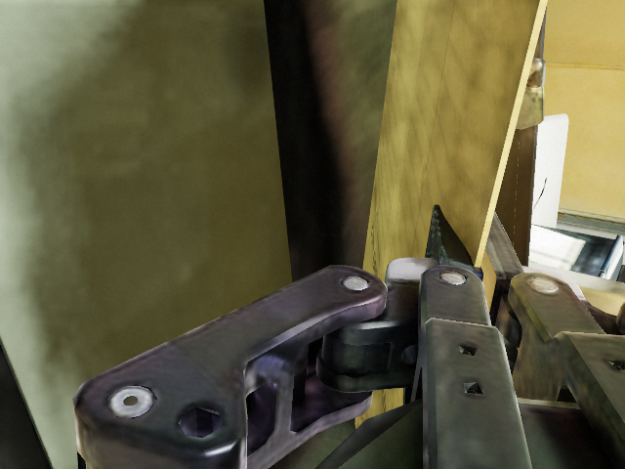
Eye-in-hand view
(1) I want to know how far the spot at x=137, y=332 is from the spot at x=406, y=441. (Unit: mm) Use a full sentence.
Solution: In the real scene, the spot at x=137, y=332 and the spot at x=406, y=441 are separated by 249 mm, point to point.
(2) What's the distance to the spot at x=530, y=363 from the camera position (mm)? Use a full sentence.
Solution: From the look of it, the spot at x=530, y=363 is 109 mm from the camera.
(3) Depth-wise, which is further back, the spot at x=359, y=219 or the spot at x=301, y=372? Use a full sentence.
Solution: From the camera's viewpoint, the farther of the spot at x=359, y=219 and the spot at x=301, y=372 is the spot at x=359, y=219.
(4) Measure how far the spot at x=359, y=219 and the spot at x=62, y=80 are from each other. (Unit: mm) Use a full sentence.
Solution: Going straight from the spot at x=359, y=219 to the spot at x=62, y=80 covers 219 mm.
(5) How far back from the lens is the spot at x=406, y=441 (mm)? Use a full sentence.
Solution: From where the picture was taken, the spot at x=406, y=441 is about 85 mm away.
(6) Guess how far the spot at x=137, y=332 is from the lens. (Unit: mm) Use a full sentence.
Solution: Along the camera's viewing axis, the spot at x=137, y=332 is 312 mm out.
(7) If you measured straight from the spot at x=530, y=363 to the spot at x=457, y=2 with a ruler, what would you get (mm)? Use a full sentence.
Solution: The spot at x=457, y=2 lies at a distance from the spot at x=530, y=363 of about 93 mm.
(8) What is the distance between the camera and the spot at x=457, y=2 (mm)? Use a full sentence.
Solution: From where the picture was taken, the spot at x=457, y=2 is about 158 mm away.
